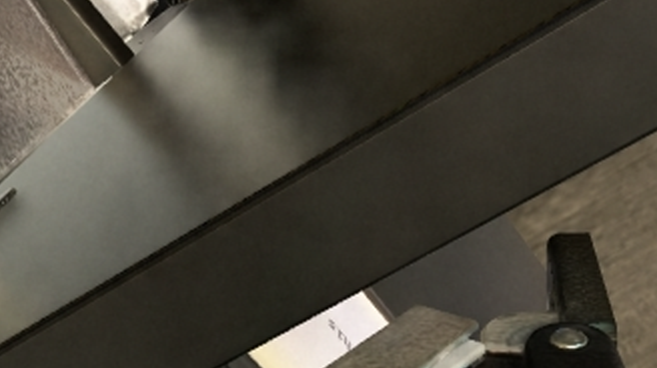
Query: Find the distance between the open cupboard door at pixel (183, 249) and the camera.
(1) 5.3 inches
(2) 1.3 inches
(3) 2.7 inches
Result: 1
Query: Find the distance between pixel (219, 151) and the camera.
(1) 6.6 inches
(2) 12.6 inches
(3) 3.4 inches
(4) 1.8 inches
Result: 1
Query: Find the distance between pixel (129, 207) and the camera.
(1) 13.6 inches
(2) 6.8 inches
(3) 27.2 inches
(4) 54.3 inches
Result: 2
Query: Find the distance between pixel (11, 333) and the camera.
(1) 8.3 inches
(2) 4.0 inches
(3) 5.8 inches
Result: 3
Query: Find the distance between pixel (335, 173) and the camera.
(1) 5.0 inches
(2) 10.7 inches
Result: 1
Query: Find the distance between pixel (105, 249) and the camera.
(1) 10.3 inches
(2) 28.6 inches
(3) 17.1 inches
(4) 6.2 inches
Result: 4
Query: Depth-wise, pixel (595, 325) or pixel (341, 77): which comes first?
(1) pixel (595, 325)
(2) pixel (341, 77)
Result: 1
